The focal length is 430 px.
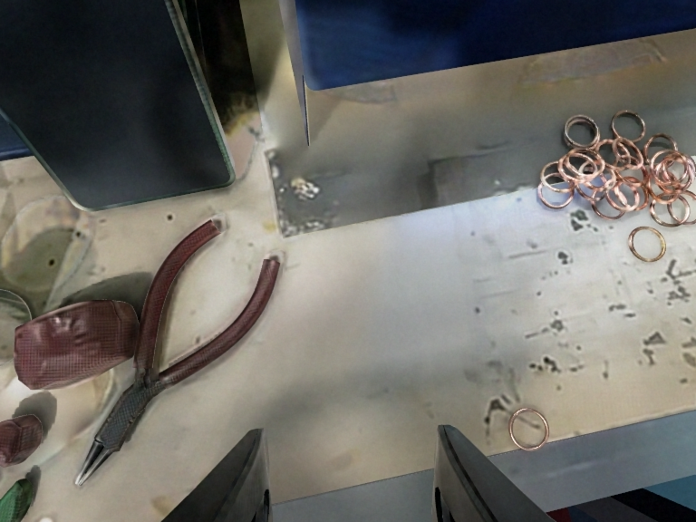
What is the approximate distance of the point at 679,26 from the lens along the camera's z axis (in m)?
0.119

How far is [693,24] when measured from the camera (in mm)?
119

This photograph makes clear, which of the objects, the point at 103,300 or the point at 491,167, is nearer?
the point at 103,300

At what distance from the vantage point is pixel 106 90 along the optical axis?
0.180m

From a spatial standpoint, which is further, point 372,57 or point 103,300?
point 103,300

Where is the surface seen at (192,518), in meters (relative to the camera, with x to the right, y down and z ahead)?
(-0.022, 0.037, 0.062)

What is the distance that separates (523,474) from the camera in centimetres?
21.4

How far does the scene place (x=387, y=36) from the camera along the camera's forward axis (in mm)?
105

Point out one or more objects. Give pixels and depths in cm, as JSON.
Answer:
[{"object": "red handled pliers", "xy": [172, 375], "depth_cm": 21.0}, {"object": "copper ring", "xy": [513, 417], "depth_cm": 21.8}, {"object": "reddish-brown block", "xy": [74, 357], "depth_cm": 19.8}]

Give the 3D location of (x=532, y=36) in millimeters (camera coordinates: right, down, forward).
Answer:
(48, -58, 112)

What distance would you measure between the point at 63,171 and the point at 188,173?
0.056 m

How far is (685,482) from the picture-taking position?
662 millimetres

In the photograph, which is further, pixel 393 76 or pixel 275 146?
pixel 275 146

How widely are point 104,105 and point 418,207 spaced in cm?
15.7

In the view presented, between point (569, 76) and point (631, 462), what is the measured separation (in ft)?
0.711

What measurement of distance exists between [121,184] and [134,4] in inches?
3.56

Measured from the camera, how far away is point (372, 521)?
0.681 ft

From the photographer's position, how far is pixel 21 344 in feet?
0.651
